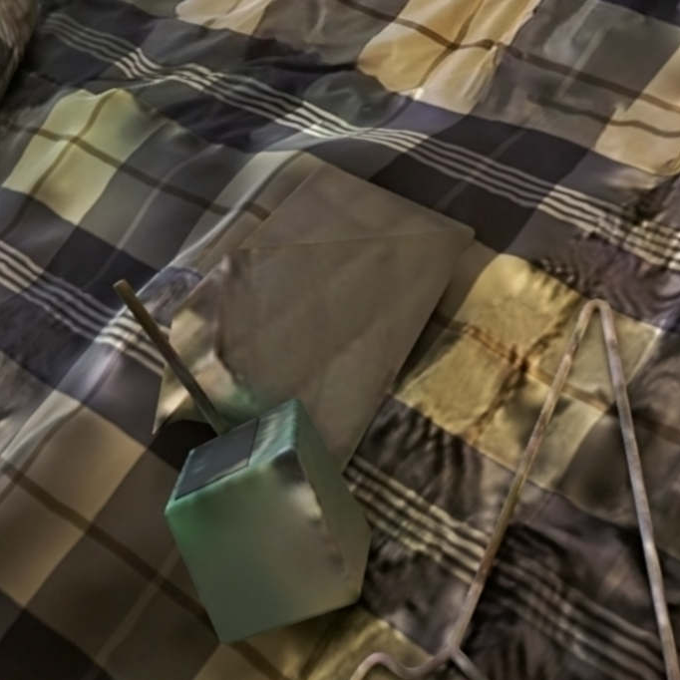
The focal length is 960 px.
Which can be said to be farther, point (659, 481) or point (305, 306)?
point (305, 306)

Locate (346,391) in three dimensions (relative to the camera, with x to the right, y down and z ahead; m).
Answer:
(0.005, 0.042, 0.785)

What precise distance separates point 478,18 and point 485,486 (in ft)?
1.697

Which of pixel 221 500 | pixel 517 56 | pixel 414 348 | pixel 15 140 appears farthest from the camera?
pixel 15 140

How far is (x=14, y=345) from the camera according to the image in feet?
3.162

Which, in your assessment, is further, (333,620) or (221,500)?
(333,620)

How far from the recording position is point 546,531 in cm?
71.7

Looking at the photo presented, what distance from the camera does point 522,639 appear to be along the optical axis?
0.673 metres

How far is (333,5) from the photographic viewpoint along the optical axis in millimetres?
1048

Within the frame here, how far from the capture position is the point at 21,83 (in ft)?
3.957

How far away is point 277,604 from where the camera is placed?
0.679 m

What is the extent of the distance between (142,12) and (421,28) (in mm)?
398

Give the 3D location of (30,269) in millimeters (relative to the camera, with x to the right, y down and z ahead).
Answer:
(-332, -76, 1037)

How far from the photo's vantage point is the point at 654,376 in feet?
2.435

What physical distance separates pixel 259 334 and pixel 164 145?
376mm

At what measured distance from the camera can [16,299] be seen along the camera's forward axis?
1010mm

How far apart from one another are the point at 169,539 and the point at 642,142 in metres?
0.555
